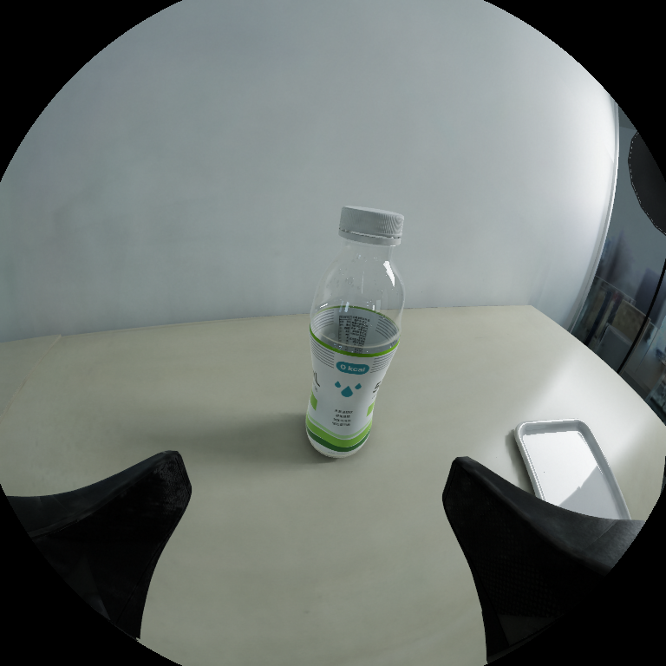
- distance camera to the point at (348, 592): 0.12 m
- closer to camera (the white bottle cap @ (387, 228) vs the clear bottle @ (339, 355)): The white bottle cap
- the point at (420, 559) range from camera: 0.15 m
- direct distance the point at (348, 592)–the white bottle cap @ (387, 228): 0.26 m
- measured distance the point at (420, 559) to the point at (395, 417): 0.17 m
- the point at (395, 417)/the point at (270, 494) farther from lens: The point at (395, 417)
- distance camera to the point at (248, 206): 0.35 m
